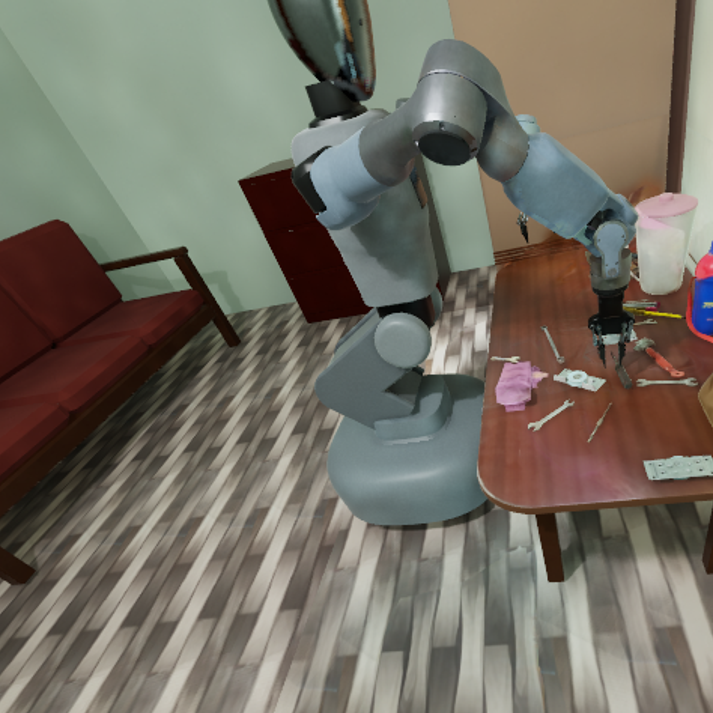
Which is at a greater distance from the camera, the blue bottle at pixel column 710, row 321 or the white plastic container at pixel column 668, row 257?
The white plastic container
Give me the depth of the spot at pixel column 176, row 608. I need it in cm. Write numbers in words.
One hundred fifty-one centimetres
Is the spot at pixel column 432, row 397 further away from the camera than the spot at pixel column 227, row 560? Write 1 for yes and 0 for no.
0
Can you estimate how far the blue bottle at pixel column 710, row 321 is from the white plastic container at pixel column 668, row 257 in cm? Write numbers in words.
Twenty-six centimetres
